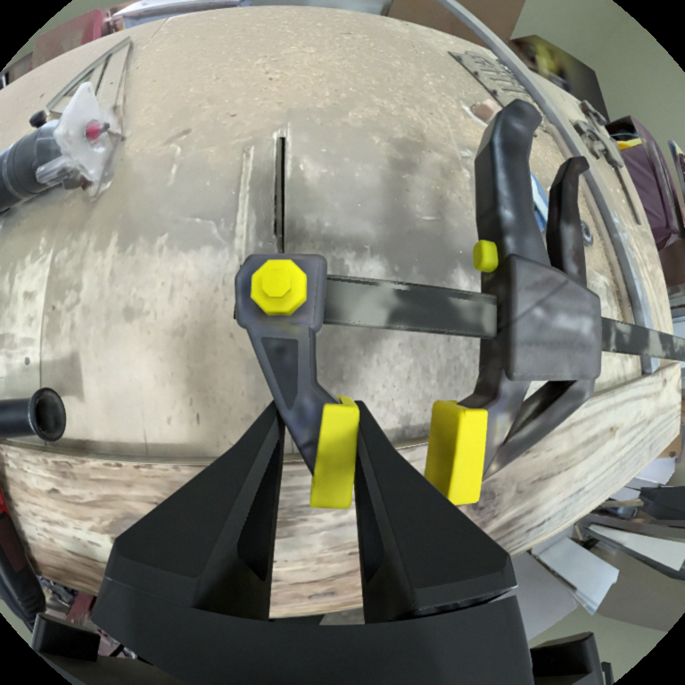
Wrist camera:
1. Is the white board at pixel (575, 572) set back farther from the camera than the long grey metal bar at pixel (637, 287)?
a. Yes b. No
a. Yes
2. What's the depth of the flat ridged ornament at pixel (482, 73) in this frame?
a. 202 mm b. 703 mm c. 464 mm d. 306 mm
d. 306 mm
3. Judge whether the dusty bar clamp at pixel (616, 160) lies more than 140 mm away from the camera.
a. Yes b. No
a. Yes
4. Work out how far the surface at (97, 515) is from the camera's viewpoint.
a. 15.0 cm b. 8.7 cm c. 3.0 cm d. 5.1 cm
a. 15.0 cm
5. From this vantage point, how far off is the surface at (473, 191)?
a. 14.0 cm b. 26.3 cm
b. 26.3 cm
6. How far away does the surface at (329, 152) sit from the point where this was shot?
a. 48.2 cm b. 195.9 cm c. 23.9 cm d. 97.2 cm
c. 23.9 cm
